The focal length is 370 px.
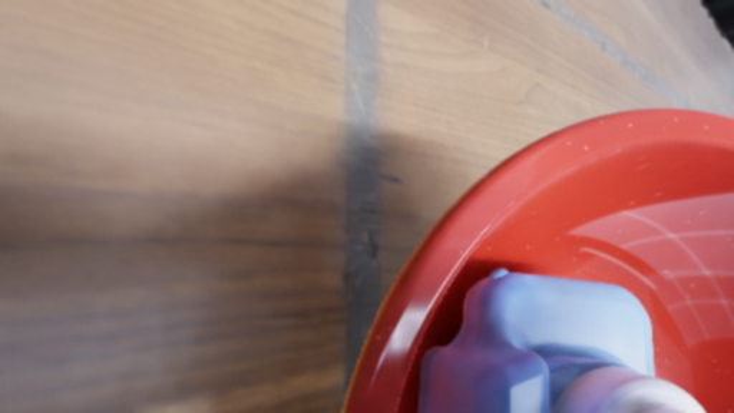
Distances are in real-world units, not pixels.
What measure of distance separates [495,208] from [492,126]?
0.586 feet

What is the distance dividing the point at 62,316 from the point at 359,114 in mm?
125

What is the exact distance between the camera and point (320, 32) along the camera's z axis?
159mm

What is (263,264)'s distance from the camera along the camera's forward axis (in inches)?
5.24

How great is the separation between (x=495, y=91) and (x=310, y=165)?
0.15 m

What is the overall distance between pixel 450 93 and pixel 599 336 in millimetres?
150

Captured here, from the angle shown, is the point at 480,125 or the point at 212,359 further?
the point at 480,125

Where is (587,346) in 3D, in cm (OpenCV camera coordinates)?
(5.6, 3.5, 9.4)

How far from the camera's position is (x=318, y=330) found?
0.14m

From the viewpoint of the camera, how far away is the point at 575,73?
1.043 ft

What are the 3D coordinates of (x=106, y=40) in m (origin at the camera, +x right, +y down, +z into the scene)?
(-0.078, -0.049, 0.111)

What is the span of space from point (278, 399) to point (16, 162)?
0.10 m

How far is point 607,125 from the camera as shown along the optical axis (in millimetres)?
77

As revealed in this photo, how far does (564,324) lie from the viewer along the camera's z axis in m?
0.09

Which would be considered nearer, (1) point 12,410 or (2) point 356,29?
(1) point 12,410

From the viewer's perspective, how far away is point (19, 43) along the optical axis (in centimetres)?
9.9

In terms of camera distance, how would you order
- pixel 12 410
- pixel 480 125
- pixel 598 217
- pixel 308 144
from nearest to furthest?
1. pixel 12 410
2. pixel 598 217
3. pixel 308 144
4. pixel 480 125

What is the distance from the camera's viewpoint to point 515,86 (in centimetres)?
25.4

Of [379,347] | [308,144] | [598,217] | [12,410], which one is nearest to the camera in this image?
[379,347]

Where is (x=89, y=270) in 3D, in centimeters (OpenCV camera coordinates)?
(-7.7, 1.8, 10.3)

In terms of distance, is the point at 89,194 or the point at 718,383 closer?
the point at 89,194

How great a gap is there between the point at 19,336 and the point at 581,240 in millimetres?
164

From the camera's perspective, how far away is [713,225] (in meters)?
0.11
